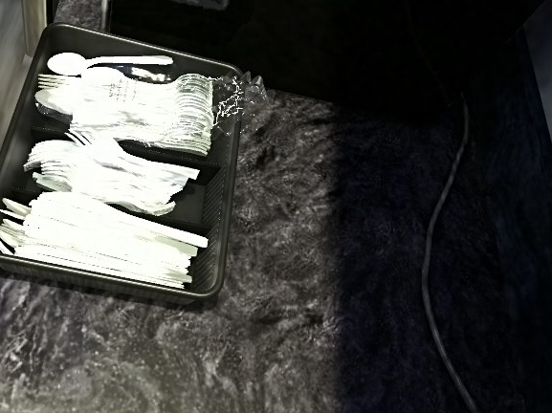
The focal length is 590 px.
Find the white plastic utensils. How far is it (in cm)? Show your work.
Pixel: (160, 103)
Endpoints: (65, 86), (269, 118)
Size in the image = √((269 - 65)² + (118 - 86)²) = 206 px
Physical size ≈ 23.5 cm
Distance = focal length · physical size / size in the image = 590 · 23.5 / 206 = 67.3 cm
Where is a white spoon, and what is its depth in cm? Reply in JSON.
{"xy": [71, 65], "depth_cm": 68.2}
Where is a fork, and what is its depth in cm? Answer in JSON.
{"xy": [107, 156], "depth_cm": 63.0}
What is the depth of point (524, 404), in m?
0.669
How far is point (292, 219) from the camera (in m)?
0.714
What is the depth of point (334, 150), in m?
0.778
